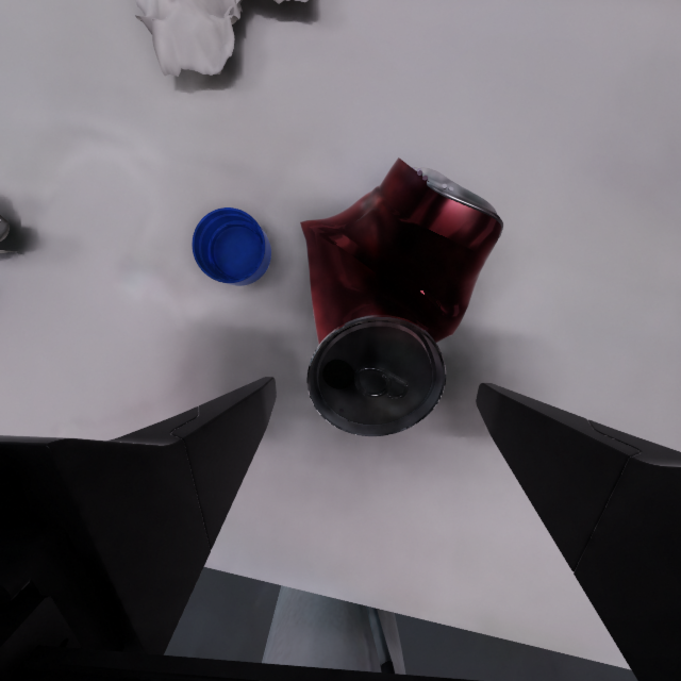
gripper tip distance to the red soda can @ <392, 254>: 6.0 centimetres.
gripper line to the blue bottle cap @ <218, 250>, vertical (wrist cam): Up by 5.9 centimetres.
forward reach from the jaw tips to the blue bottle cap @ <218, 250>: 5.5 centimetres.
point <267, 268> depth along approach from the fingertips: 5.3 centimetres.
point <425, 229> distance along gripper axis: 1.1 centimetres.
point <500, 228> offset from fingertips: Right by 4.6 centimetres / up by 6.5 centimetres / forward by 1.1 centimetres.
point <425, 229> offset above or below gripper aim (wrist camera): Up by 6.5 centimetres.
